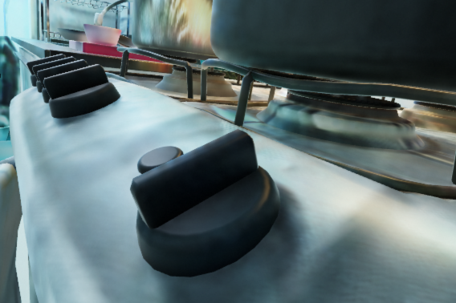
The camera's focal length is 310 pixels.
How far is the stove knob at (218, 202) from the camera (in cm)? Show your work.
Actual size: about 4.3 cm
Edge pixels: (138, 241), (272, 178)
Size in the image = sqrt((272 - 138)^2 + (241 - 178)^2) = 148 px
Depth = focal length * actual size / size in the image = 310 * 4.3 / 148 = 9.0 cm
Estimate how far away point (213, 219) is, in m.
0.085
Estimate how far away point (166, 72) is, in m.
0.721
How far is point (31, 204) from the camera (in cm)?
13.7
